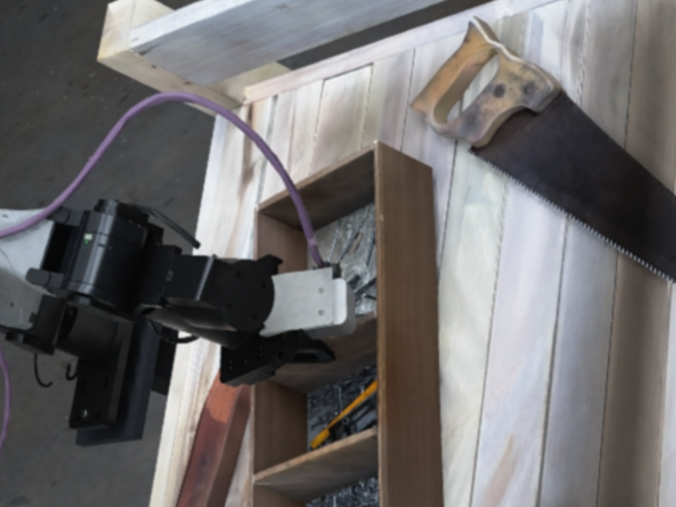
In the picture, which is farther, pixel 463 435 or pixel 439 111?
pixel 439 111

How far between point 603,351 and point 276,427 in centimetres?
33.7

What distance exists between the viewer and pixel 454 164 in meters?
1.64

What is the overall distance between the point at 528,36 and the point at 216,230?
42.8cm

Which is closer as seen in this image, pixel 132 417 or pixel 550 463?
pixel 550 463

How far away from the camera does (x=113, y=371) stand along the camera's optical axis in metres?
1.87

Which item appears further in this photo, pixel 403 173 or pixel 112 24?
pixel 112 24

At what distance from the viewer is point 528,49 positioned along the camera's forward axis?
1609 millimetres

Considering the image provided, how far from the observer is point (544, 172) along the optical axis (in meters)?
1.53

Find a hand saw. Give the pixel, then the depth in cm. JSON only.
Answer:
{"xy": [539, 117], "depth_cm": 155.3}

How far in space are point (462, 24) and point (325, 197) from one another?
20.6 cm

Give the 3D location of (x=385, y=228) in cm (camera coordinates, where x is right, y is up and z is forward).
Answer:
(4.1, 2.2, 156.5)

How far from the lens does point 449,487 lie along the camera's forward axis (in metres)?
1.50

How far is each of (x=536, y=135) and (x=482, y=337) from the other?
7.07 inches

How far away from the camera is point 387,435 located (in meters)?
1.48

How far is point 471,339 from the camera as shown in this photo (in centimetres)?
154.1

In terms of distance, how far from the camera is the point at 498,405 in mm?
1493

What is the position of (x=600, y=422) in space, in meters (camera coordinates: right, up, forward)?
(0.204, -0.131, 1.406)
